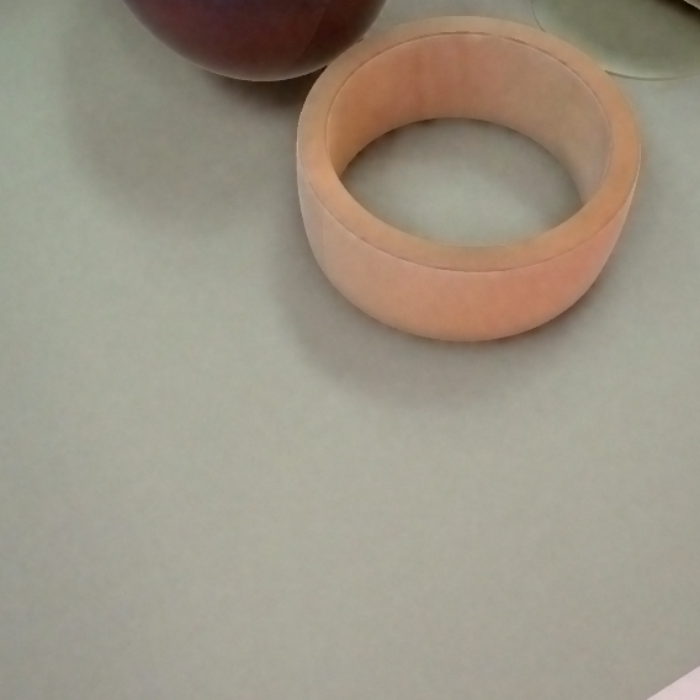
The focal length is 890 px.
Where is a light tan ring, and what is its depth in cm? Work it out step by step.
Pixel: (386, 265)
Endpoints: (297, 178), (637, 178)
Apparent size = 637 - 297 = 340 px
Physical size ≈ 3.9 cm
Distance = focal length × physical size / apparent size = 890 × 3.9 / 340 = 10.2 cm
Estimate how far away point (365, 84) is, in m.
0.12
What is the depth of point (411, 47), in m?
0.12
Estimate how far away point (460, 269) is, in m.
0.10
